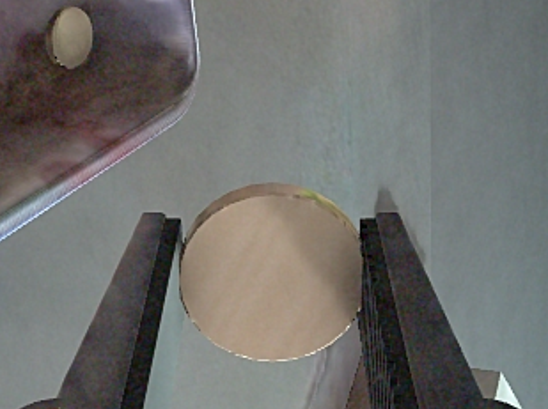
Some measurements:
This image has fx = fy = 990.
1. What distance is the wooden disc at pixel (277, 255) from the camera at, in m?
0.18
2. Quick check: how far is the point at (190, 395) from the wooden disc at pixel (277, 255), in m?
1.66
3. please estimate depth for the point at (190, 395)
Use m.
1.79
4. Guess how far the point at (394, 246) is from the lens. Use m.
0.17
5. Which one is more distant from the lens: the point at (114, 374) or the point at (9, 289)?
point at (9, 289)
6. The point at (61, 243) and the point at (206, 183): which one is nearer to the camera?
point at (61, 243)
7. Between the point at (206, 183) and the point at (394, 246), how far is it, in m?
1.64
